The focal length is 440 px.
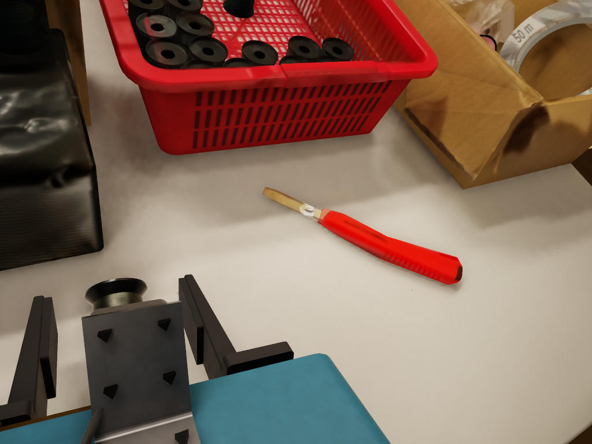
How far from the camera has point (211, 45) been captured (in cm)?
34.3

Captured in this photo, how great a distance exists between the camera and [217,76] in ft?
0.791

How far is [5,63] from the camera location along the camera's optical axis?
0.218 metres

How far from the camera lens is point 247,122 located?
30.6 centimetres

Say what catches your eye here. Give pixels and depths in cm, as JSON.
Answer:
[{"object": "spool", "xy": [266, 58], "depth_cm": 35.5}, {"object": "red knife", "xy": [358, 233], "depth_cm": 31.3}]

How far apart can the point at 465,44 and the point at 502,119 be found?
0.236ft

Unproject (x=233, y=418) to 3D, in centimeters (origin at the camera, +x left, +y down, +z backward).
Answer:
(1.9, 6.1, -13.6)

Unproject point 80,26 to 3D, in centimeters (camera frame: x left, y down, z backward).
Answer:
(12.1, -11.0, -24.7)

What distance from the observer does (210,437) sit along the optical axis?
12.9 centimetres

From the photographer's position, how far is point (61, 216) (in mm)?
218

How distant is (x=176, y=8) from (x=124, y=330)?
0.310 m

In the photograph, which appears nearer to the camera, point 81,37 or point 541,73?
point 81,37

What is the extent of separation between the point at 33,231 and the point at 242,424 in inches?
6.05

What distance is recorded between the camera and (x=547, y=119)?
0.335 metres

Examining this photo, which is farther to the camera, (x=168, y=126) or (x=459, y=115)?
(x=459, y=115)

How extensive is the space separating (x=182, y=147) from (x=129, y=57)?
0.283ft

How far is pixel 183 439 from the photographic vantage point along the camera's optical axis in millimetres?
123

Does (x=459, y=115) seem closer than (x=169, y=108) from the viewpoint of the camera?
No
